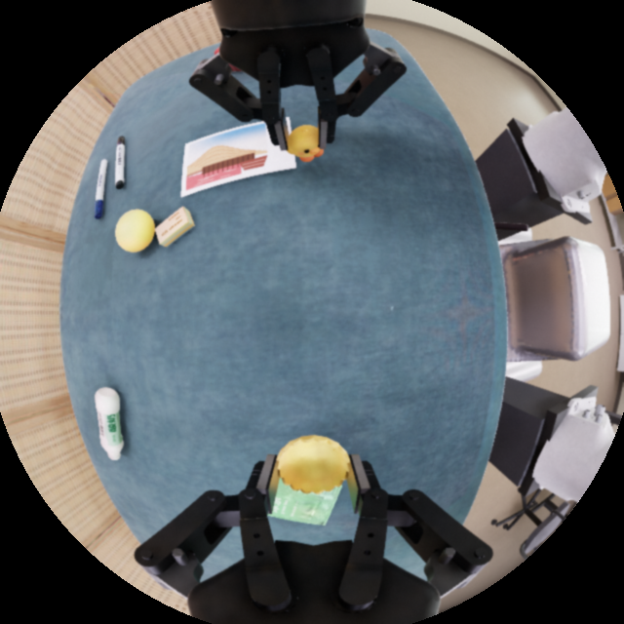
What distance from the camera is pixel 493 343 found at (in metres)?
0.196

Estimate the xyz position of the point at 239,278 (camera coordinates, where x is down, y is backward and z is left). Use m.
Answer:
(-0.033, -0.209, 0.070)

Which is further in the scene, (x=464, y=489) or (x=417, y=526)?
(x=464, y=489)

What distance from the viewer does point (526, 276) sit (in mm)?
285

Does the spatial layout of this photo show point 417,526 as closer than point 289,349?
Yes

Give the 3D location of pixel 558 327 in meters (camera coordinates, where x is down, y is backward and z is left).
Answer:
(0.025, -0.211, -0.407)

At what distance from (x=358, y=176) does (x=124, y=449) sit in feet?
1.618

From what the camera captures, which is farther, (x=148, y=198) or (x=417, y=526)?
(x=148, y=198)

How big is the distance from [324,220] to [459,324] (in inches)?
6.82

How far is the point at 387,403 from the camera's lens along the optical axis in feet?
0.661

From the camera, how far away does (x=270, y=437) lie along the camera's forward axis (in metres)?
0.206

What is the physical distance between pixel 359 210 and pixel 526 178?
0.328m

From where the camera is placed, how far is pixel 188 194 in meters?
0.211

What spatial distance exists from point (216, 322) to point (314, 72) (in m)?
0.220

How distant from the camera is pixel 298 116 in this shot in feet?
0.686

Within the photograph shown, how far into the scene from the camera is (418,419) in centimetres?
19.9

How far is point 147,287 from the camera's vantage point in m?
0.215
